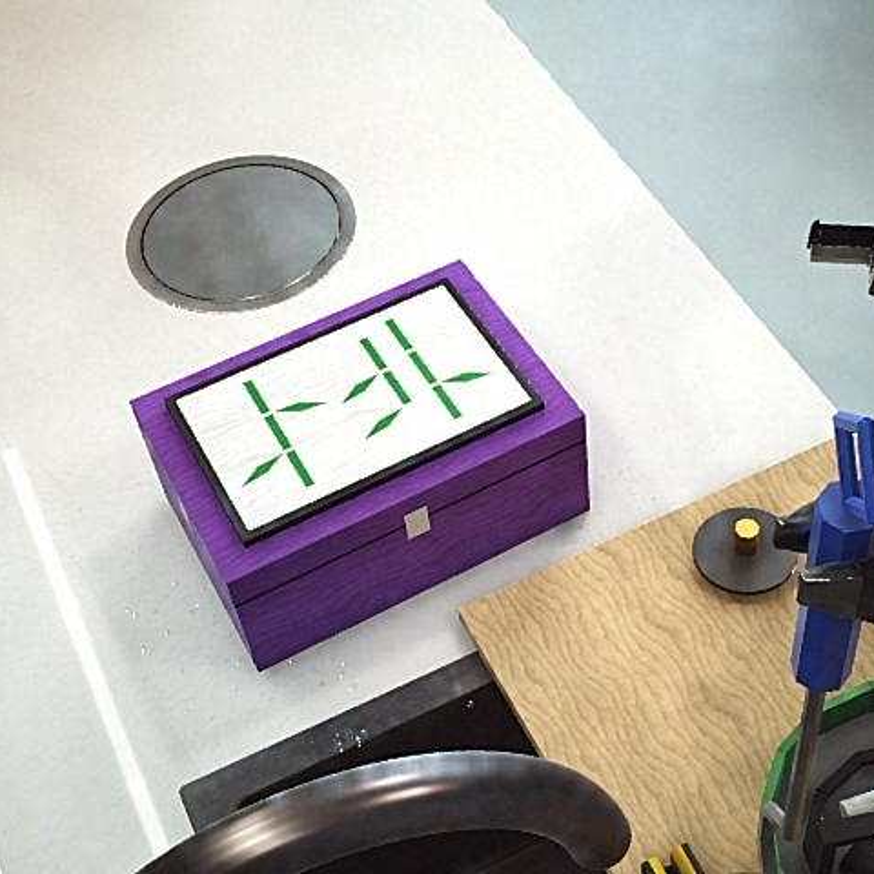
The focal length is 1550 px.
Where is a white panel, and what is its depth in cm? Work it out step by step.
Pixel: (275, 461)
Opposite edges: (204, 474), (494, 338)
Size in pixels = √((494 − 204)² + (474 − 338)²) = 320 px
Real size ≈ 18.9 cm
Distance = focal length × real size / size in pixels = 1550 × 18.9 / 320 = 91.5 cm
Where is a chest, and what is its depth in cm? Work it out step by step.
Pixel: (496, 507)
Opposite edges: (189, 539), (545, 364)
Size in pixels = √((545 − 189)² + (539 − 364)²) = 397 px
Real size ≈ 23.1 cm
Distance = focal length × real size / size in pixels = 1550 × 23.1 / 397 = 90.2 cm
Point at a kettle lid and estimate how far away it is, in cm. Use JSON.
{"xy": [729, 541], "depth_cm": 91.7}
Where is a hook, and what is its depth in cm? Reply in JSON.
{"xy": [814, 654], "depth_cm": 39.7}
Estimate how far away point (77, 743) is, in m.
0.885
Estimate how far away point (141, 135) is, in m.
1.238
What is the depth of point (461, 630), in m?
0.917
